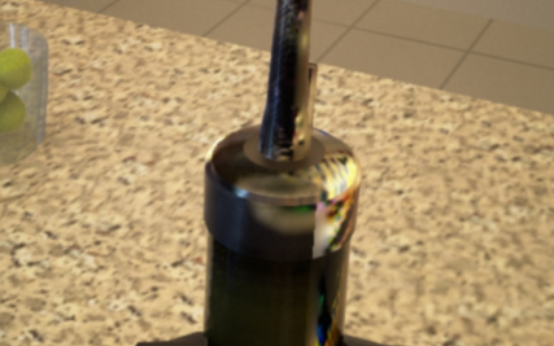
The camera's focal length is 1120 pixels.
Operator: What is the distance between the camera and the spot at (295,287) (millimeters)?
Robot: Looks like 194 millimeters.
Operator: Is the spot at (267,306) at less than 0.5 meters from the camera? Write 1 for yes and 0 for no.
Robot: 1
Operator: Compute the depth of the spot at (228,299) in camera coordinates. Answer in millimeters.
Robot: Roughly 199 millimeters from the viewpoint.
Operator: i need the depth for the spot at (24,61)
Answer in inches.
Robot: It's 28.0 inches away.
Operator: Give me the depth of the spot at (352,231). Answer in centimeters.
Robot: I'd estimate 19.7 centimeters.
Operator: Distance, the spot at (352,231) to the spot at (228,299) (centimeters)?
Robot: Somewhere around 2.5 centimeters.
